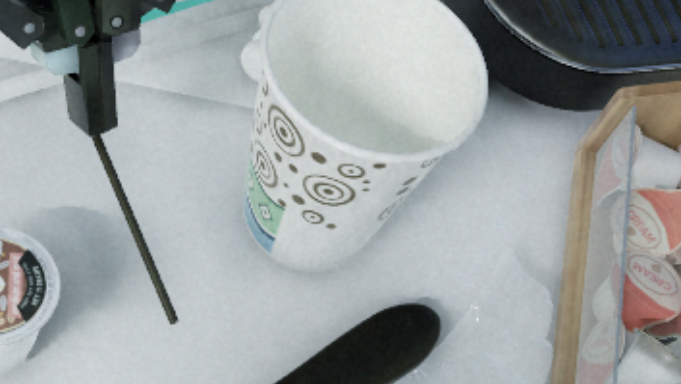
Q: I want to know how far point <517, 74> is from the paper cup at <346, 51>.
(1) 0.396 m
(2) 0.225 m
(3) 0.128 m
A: (3)
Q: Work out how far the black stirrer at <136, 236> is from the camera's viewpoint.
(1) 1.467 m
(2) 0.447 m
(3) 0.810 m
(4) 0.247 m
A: (2)
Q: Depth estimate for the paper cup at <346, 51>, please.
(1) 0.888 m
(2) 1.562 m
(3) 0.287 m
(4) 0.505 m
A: (4)
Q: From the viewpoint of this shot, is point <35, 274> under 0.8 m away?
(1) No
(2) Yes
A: (2)
